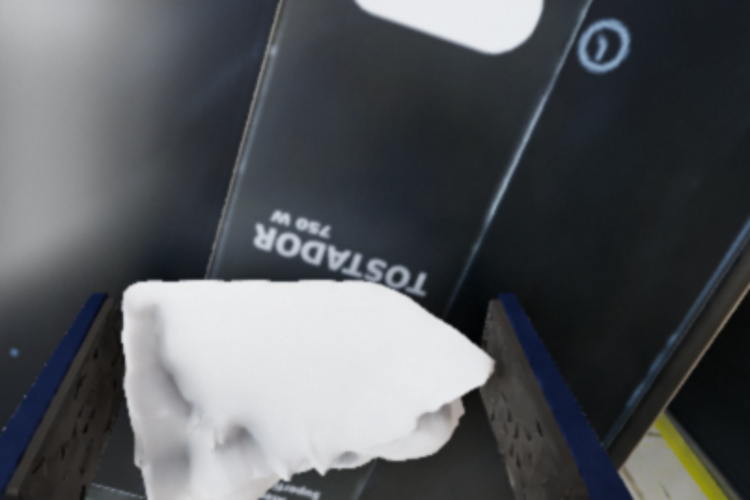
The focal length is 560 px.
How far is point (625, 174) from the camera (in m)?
0.131
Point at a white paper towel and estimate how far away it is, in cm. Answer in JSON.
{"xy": [254, 418], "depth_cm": 13.1}
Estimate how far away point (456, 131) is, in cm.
12.6
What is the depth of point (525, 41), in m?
0.119
